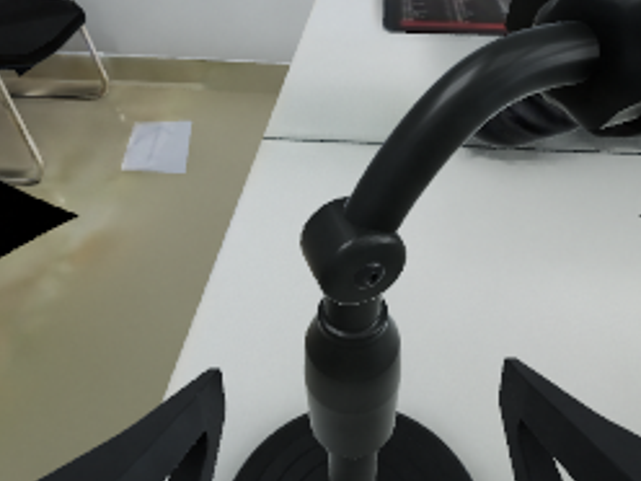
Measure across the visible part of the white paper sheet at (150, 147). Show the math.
True span ≈ 21.4 cm
Edge pixels: (126, 147), (188, 147)
Span in the image = 188 − 126 = 62 px
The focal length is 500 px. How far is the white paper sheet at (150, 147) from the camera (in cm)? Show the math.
Depth = focal length × true span ÷ span in the image = 500 × 21.4 ÷ 62 = 172.6 cm
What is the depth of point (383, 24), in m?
0.644
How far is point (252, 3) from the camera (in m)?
1.831
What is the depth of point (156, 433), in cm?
8.8
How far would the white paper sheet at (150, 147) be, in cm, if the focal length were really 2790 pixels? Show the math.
Depth = focal length × true span ÷ span in the image = 2790 × 21.4 ÷ 62 = 963.0 cm
